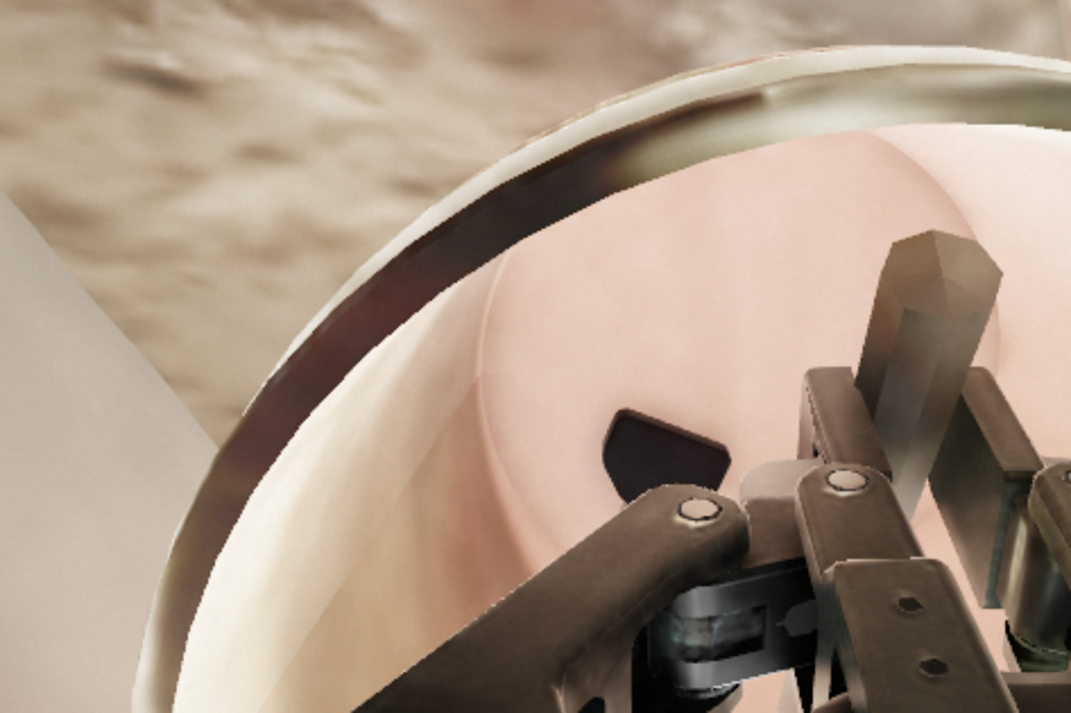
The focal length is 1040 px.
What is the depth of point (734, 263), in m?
0.313
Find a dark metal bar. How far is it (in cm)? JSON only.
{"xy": [920, 304], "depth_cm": 13.2}
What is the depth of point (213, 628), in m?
0.140
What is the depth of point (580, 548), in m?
0.111
